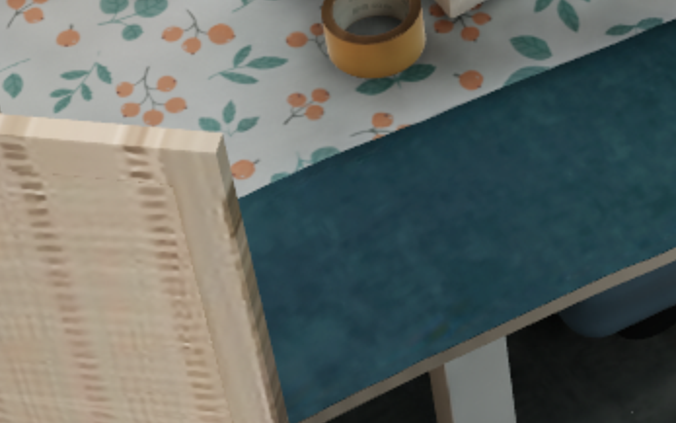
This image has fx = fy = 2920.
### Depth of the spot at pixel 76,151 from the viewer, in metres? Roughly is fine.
1.5 m.

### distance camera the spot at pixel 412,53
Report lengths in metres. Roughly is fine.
2.9 m.

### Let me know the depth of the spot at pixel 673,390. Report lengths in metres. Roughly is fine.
3.5 m.

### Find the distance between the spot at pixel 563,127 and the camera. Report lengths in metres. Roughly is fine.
2.8 m.

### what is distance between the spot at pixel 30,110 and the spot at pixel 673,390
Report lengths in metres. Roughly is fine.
1.0 m.

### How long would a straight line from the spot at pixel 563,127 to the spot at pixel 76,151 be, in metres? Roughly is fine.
1.3 m.

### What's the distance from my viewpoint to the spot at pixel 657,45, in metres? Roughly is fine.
2.9 m.

